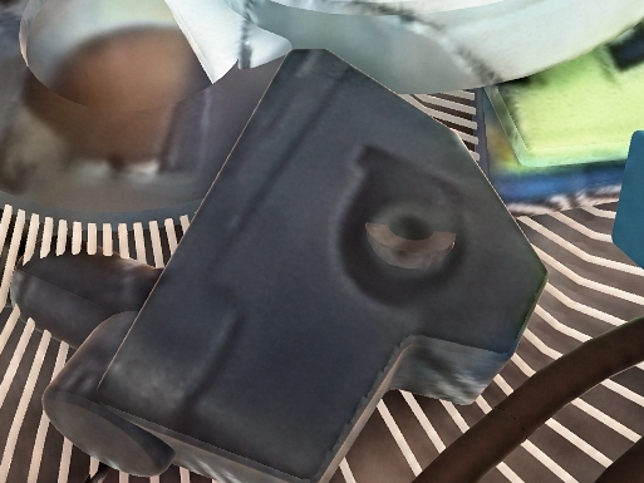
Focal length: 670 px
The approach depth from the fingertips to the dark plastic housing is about 0.4in.
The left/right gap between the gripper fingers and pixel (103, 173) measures 1.1in left.
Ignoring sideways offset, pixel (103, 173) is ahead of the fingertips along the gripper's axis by 1.3in.
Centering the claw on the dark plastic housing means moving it 0.0in right and 0.6in down.
